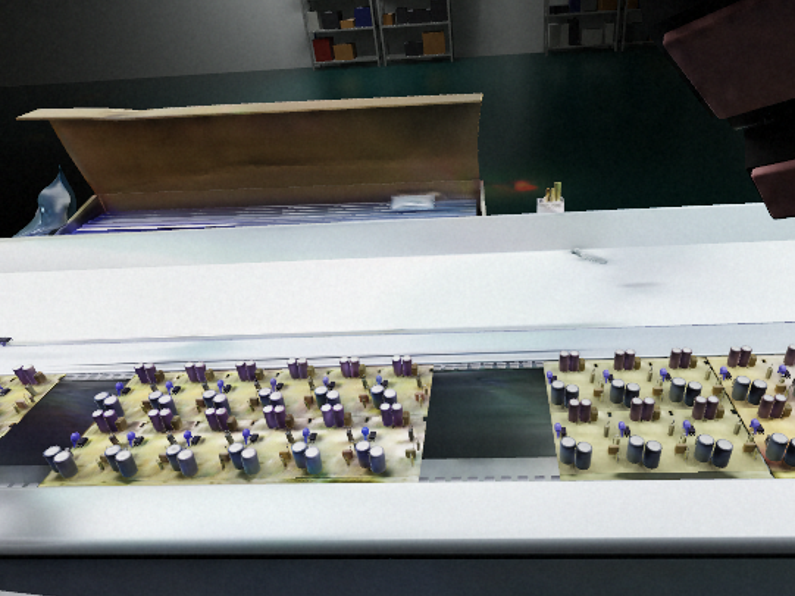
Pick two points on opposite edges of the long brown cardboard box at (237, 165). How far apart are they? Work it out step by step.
Physical span ≈ 61.0 cm
Endpoints: (79, 171), (477, 157)
Span in pixels = √((477 − 79)² + (171 − 157)²) = 398 px
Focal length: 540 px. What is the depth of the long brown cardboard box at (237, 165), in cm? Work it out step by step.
Distance = focal length × physical span / span in pixels = 540 × 61.0 / 398 = 82.8 cm
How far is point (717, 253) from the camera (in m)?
0.68
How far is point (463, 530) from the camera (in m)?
0.37
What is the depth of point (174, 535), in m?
0.38
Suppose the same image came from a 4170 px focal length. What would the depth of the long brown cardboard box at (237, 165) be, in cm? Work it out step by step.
Distance = focal length × physical span / span in pixels = 4170 × 61.0 / 398 = 639.1 cm
